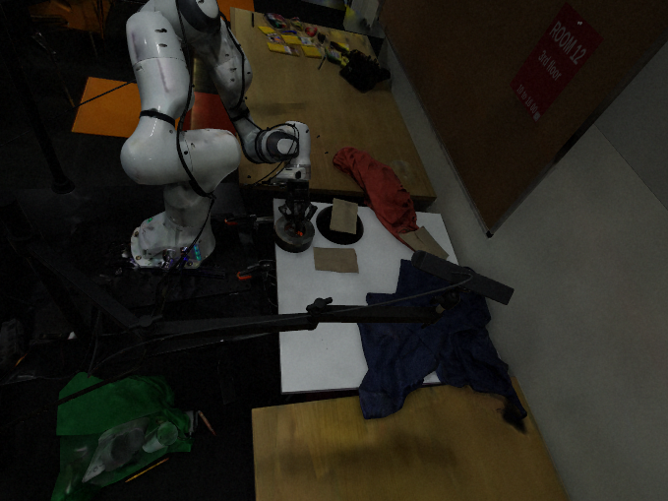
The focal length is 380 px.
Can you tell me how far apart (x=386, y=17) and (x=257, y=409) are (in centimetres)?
235.9

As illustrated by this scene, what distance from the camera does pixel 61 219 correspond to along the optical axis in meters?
1.15

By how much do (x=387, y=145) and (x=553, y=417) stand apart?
138.7cm

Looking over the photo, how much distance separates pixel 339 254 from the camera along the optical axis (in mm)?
1444

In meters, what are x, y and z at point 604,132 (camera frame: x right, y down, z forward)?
(0.750, -0.326, 1.027)

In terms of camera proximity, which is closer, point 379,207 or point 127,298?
point 127,298

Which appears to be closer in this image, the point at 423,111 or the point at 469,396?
the point at 469,396

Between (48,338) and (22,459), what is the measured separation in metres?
0.90

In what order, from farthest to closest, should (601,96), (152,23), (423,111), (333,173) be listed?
1. (423,111)
2. (333,173)
3. (601,96)
4. (152,23)

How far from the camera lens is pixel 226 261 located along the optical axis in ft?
3.92

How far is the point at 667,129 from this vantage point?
87.8 centimetres

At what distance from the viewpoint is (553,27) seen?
3.871 ft

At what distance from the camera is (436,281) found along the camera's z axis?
58.37 inches

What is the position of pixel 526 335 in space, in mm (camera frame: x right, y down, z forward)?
(664, 291, 1274)

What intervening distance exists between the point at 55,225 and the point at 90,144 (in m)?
1.54

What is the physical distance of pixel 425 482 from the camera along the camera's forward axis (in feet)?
3.40

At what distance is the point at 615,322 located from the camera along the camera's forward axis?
985mm
